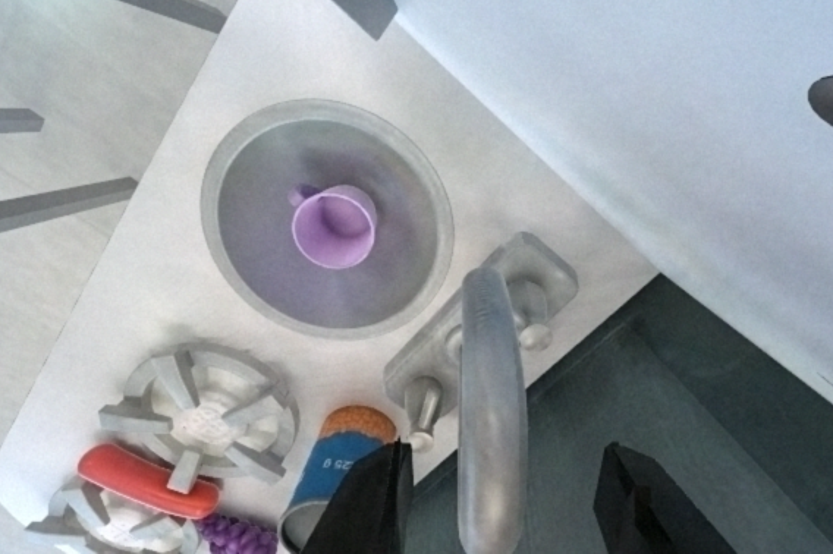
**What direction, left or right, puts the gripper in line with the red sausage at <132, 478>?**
left

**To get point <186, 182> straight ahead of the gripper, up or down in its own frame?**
up

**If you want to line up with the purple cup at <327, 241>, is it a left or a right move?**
left

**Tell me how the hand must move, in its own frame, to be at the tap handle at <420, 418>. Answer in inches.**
left by 1.4 in, then down by 3.3 in, then forward by 4.0 in

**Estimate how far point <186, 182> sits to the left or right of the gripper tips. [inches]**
left by 7.0 in

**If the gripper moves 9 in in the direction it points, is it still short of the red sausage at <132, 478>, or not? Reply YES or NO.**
NO

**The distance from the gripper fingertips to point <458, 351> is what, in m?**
0.148 m

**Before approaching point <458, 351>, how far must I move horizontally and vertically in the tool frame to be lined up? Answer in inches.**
left by 0.4 in, then down by 2.3 in

